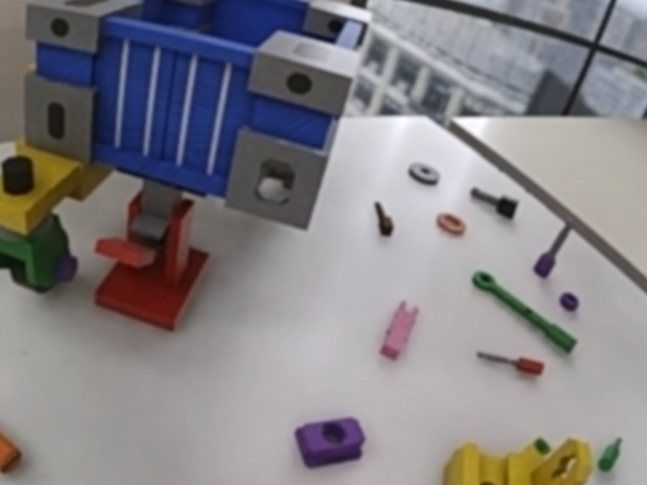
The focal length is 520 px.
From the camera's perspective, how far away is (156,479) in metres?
0.293

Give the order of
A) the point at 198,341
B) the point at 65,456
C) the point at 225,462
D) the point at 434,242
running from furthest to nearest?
the point at 434,242
the point at 198,341
the point at 225,462
the point at 65,456

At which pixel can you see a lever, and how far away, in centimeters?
[551, 334], 50.0 centimeters

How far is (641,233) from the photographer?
0.809 meters

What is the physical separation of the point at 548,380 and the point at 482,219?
0.271 metres

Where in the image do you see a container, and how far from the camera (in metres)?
[242,69], 0.305 metres

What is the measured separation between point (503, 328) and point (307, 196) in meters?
0.283

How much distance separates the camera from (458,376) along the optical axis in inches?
17.18

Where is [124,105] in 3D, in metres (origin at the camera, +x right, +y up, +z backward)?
(-0.135, 0.094, -0.327)

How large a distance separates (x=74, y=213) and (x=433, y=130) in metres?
0.631

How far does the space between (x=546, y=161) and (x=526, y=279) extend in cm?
44.6

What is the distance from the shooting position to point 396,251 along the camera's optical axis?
0.563 metres

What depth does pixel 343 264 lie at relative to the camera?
20.47 inches

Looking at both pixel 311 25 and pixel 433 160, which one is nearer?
pixel 311 25

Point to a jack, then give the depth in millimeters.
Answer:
[159,245], 383 millimeters

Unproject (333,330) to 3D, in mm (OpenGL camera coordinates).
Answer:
(9, -76, -443)

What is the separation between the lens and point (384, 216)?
0.583 m

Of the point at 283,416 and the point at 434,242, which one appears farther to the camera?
the point at 434,242

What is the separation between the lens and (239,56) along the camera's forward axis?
0.969 ft

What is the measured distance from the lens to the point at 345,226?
22.58 inches
